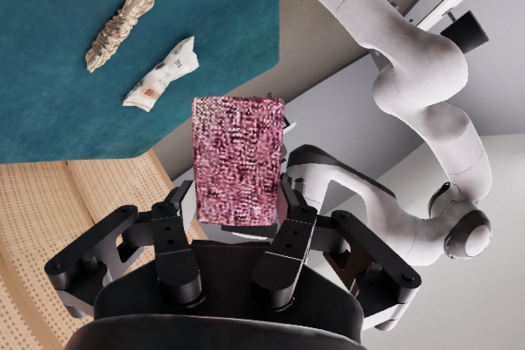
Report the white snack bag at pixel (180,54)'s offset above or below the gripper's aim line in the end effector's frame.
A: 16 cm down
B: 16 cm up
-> B
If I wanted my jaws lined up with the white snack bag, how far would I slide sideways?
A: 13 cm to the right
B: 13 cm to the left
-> B
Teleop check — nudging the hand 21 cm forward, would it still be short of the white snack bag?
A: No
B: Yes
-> B
